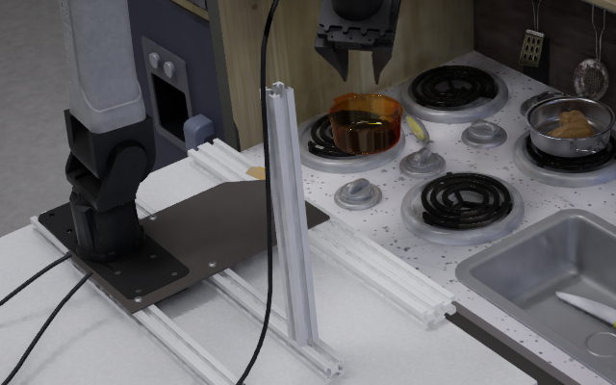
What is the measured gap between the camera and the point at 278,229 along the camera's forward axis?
1153 mm

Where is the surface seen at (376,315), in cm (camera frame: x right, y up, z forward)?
(6.4, -11.4, 126.9)

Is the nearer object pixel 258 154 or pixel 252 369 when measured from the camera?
pixel 252 369

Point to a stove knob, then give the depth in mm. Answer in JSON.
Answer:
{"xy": [426, 161], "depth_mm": 1567}

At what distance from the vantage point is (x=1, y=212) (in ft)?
8.94

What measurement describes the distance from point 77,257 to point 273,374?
0.26 m

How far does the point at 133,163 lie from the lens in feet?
4.24

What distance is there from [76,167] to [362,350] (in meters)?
0.34

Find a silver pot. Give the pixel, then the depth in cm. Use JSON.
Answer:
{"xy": [604, 116], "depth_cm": 156.6}

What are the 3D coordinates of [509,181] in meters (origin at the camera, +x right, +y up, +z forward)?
(0.227, 0.012, 1.537)

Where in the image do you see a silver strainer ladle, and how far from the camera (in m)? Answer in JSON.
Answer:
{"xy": [590, 86], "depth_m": 1.627}

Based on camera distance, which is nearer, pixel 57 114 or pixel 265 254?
pixel 265 254

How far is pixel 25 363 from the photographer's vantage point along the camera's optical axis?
1252mm

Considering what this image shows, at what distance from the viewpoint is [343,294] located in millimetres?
1301

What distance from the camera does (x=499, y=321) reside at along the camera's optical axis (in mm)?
1325

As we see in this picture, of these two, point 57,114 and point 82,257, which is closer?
point 82,257

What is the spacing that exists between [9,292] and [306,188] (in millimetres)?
376

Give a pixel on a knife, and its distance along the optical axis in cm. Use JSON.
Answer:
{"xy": [605, 314], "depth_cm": 142.0}

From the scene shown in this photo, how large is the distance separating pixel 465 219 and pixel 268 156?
0.41m

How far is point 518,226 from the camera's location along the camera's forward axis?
146.0 cm

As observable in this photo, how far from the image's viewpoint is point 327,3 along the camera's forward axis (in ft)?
4.77

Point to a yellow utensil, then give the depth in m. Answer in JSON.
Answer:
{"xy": [418, 130], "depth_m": 1.631}

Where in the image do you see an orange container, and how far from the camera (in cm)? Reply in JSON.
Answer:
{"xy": [366, 132], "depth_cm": 155.1}
